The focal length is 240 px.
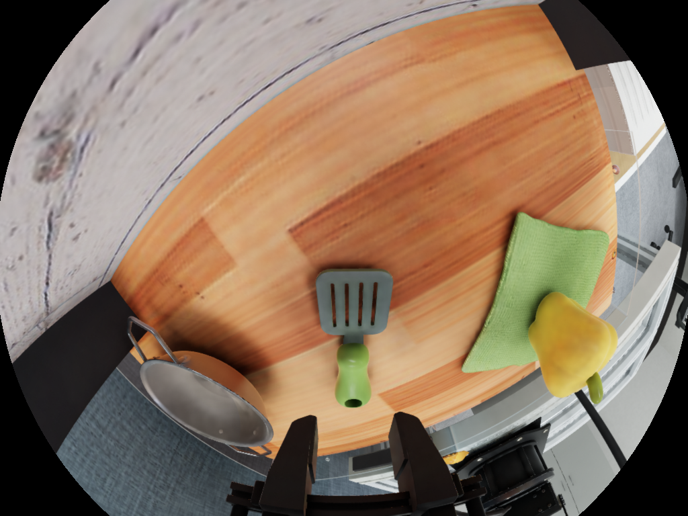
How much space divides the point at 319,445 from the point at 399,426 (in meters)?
0.151

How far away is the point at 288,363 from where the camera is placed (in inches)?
5.22

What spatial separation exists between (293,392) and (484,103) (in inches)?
7.77

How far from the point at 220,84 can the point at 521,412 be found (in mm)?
369

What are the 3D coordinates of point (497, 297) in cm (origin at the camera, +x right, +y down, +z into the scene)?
(8.2, 2.1, 10.8)

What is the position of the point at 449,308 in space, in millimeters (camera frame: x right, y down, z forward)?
(56, 26, 116)

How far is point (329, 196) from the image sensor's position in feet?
0.314

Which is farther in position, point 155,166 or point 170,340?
point 170,340

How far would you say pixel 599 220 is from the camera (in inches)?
3.70

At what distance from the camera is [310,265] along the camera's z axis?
108mm

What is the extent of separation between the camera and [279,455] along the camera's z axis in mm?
69

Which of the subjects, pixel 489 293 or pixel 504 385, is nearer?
pixel 489 293

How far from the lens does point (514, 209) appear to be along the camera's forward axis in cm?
9.6

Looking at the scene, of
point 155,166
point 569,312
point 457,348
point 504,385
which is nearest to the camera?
point 155,166

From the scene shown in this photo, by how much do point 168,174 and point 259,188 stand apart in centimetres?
4.0

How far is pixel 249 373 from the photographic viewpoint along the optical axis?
13.8 cm

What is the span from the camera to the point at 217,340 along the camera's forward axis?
0.418ft
